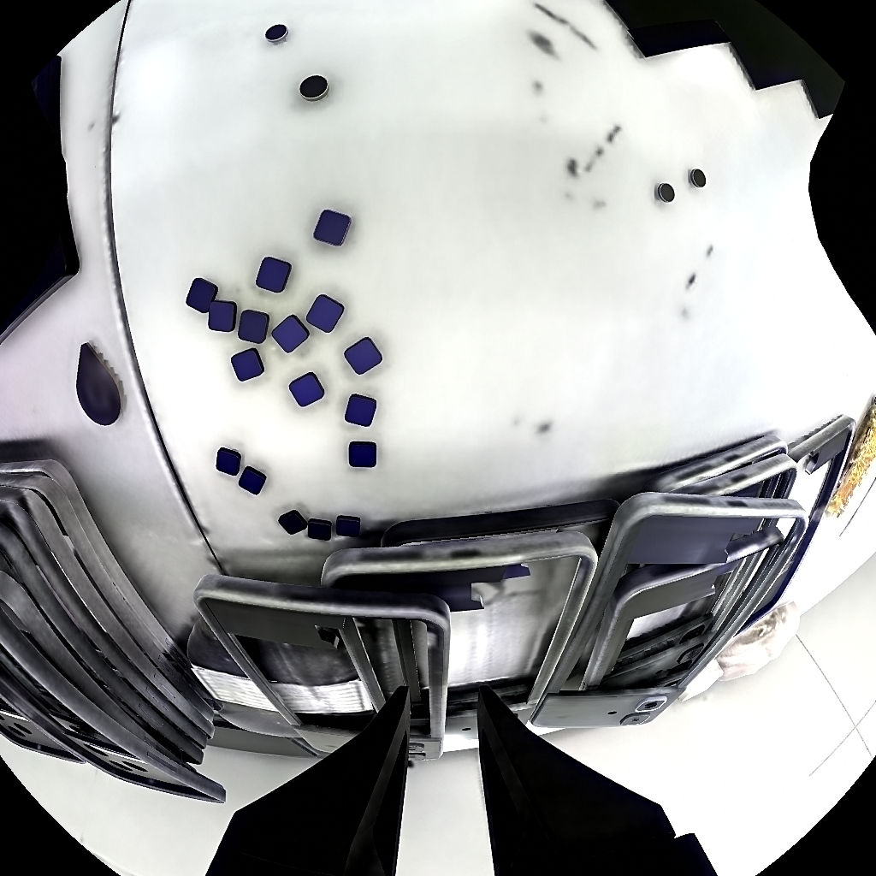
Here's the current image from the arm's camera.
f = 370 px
Q1. The spot at column 615, row 561, left or right of the fingertips, and how much? Use a full sentence.
A1. Centering the tool tip on the spot at column 615, row 561 calls for a sideways translation of 0.054 metres to the right.

Q2. Lateral offset, tool tip to the spot at column 640, row 781? Use a full sentence.
A2. Lining my fingers up with the spot at column 640, row 781 takes a sideways move of 0.172 metres to the right.

Q3. Work out how far the spot at column 168, row 581 is from the camera's viewpoint. Use a full sentence.
A3. The spot at column 168, row 581 sits 0.115 metres from the camera.

Q4. How far to go forward till I'm level with the spot at column 640, row 781? Use a full sentence.
A4. The approach depth from the fingertips to the spot at column 640, row 781 is about 0.070 metres.

Q5. How big a vertical shift, in the tool frame, aims the gripper at the spot at column 640, row 781? Use a full sentence.
A5. On the wrist cam picture, the spot at column 640, row 781 is away from where the fingers aim, vertically, by 0.219 metres down.

Q6. Give the two-axis move, ignoring depth, that centers the gripper on the spot at column 168, row 581. Use a full sentence.
A6. In the plane at right angles to the fingers, the tool must move to align with the spot at column 168, row 581 by 0.110 metres to the left and 0.025 metres up.

Q7. Would the jaws have to travel up or down in the wrist-cam image to be aimed directly at the spot at column 615, row 561? Use a full sentence.
A7. The gripper, to aim squarely at the spot at column 615, row 561, must move in the image up.

